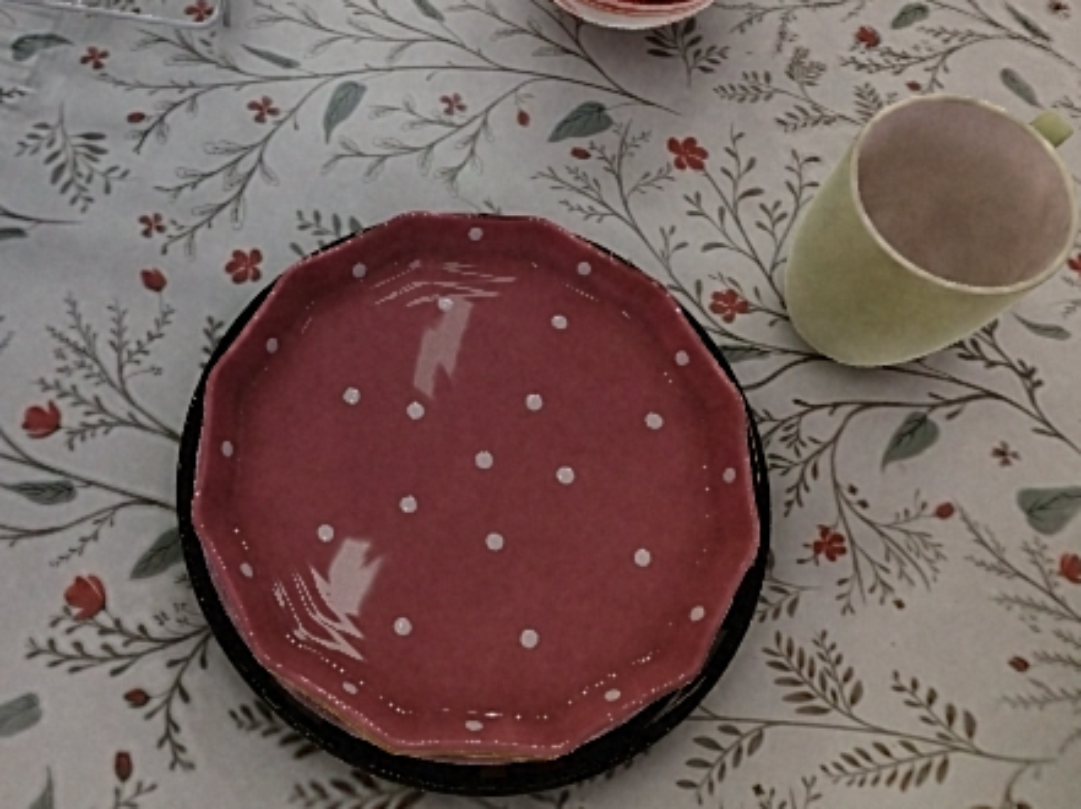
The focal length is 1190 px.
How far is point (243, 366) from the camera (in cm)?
43.4
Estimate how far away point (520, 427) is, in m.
0.436
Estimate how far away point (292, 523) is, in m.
0.417
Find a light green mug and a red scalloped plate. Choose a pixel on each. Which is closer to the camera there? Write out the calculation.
Light green mug: pixel (967, 177), depth ≈ 46.9 cm
Red scalloped plate: pixel (513, 496), depth ≈ 42.4 cm
Comparison: 42.4 < 46.9
Closer to the camera: red scalloped plate
